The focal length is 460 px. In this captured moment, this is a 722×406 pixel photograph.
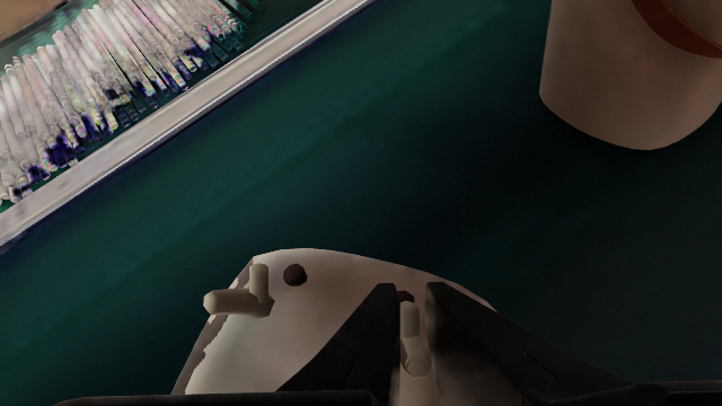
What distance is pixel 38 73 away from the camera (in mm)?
471

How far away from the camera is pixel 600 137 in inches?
11.70

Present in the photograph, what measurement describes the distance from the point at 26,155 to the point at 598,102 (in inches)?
18.12

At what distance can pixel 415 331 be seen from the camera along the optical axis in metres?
0.104

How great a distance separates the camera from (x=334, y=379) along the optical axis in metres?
0.061

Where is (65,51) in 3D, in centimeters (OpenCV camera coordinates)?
(-31.0, -15.9, 48.6)

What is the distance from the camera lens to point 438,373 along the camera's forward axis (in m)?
0.095

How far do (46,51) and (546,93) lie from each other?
1.655 feet

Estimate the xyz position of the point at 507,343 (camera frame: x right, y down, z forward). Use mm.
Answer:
(23, 22, 72)

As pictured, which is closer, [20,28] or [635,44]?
[635,44]

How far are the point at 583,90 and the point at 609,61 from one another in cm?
2.9

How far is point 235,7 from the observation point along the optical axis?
486 millimetres

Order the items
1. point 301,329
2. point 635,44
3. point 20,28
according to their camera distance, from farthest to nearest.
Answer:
point 20,28 → point 635,44 → point 301,329

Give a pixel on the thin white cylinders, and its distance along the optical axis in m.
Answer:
(27,128), 0.423 m

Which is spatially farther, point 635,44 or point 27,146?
point 27,146

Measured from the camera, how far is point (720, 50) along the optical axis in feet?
0.711

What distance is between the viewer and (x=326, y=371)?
64 millimetres

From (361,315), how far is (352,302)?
34mm
